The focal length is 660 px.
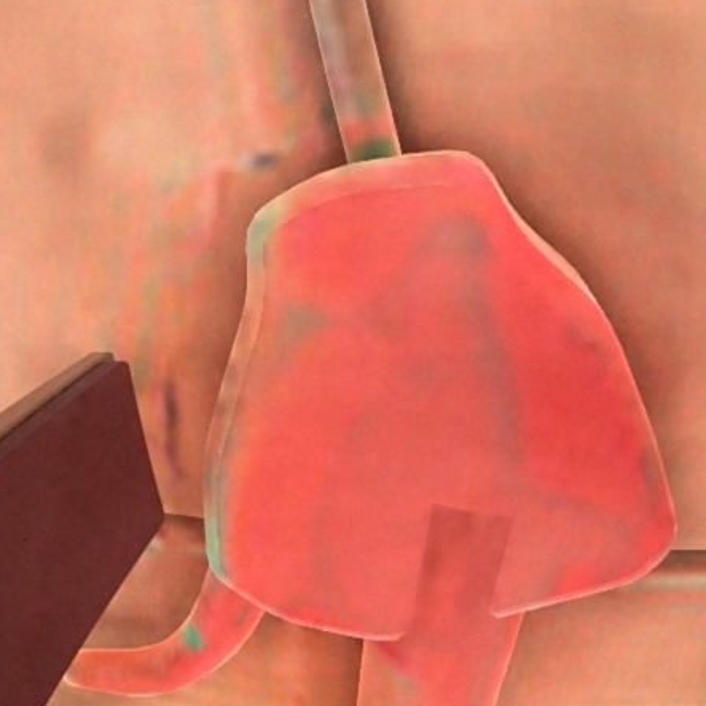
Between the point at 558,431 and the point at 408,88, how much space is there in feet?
0.16

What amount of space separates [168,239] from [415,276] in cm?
4.5

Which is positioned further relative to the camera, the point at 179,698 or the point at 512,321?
the point at 179,698

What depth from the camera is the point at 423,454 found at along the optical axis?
0.239 ft

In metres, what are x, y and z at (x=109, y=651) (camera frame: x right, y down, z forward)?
(-0.051, 0.056, 0.115)

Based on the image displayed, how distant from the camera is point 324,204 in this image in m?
0.07

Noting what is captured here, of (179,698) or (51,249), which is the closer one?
(51,249)

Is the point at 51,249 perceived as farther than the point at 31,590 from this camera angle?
Yes

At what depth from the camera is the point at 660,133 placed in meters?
0.08

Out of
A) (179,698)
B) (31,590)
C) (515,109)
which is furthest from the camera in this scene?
(179,698)

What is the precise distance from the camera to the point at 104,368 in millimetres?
77

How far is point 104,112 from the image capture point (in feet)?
0.30

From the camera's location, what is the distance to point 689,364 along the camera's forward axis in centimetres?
8.5

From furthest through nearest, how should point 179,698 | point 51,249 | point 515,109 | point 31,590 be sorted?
point 179,698, point 51,249, point 515,109, point 31,590

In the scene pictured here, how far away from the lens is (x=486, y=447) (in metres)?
0.07

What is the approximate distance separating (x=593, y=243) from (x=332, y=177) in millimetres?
38

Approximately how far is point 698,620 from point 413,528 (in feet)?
0.21

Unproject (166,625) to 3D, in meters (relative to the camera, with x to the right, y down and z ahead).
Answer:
(-0.040, 0.053, 0.122)

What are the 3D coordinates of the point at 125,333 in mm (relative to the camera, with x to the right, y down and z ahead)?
(-37, -3, 101)

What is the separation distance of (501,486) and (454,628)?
0.02 m

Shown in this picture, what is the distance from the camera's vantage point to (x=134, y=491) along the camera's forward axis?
80 mm

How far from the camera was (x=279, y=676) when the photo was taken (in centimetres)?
12.1

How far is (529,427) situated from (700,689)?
8.3cm
